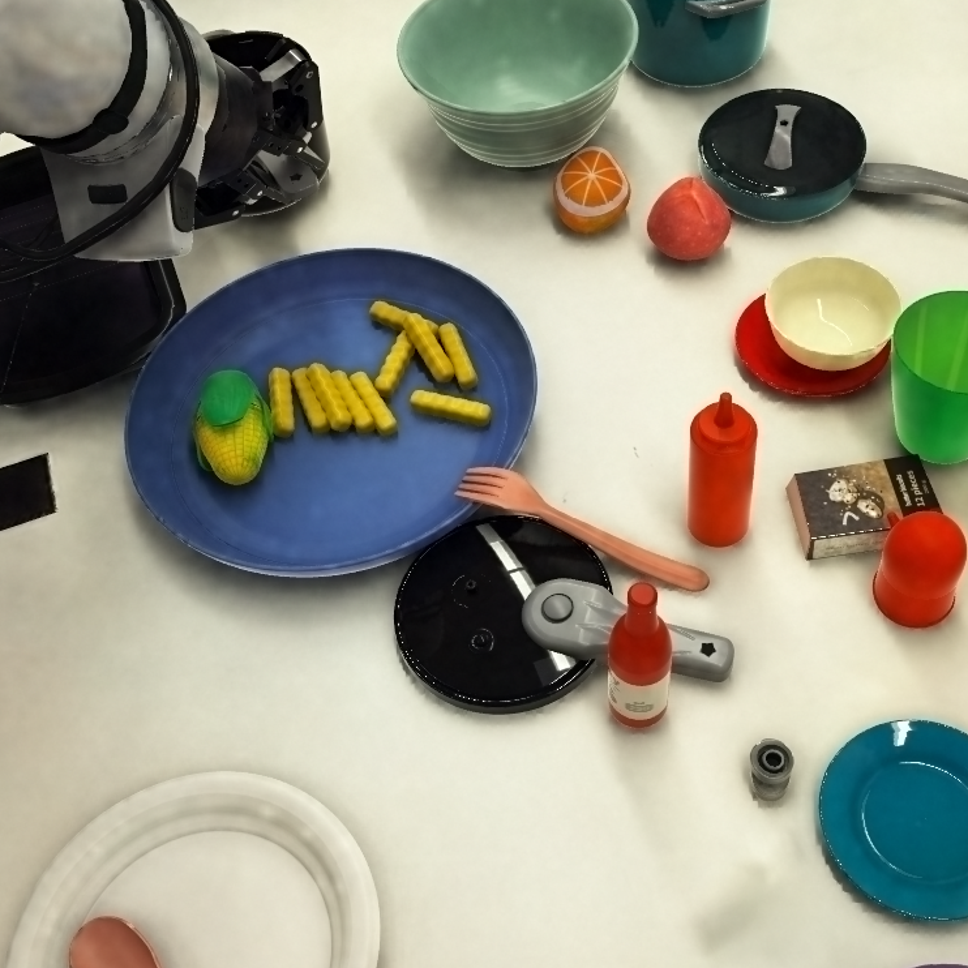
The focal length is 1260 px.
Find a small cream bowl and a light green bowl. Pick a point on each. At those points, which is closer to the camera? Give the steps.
Small cream bowl: at (838, 318), depth ≈ 79.4 cm
Light green bowl: at (500, 80), depth ≈ 95.4 cm
Comparison: 79.4 < 95.4
Answer: small cream bowl
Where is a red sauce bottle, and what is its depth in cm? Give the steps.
Location: (641, 630)
Opposite edges: (608, 654), (671, 654)
Span in pixels = 671 − 608 = 63 px
Physical span ≈ 3.1 cm
Distance from the camera = focal length × physical span / span in pixels = 1260 × 3.1 / 63 = 62.0 cm
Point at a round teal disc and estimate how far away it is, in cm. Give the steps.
Location: (954, 821)
Opposite edges: (926, 720), (926, 919)
Span in pixels = 919 − 720 = 199 px
Physical span ≈ 9.8 cm
Distance from the camera = focal length × physical span / span in pixels = 1260 × 9.8 / 199 = 62.1 cm
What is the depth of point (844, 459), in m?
0.743
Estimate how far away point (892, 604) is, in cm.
66.8
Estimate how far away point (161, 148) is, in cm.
61.2
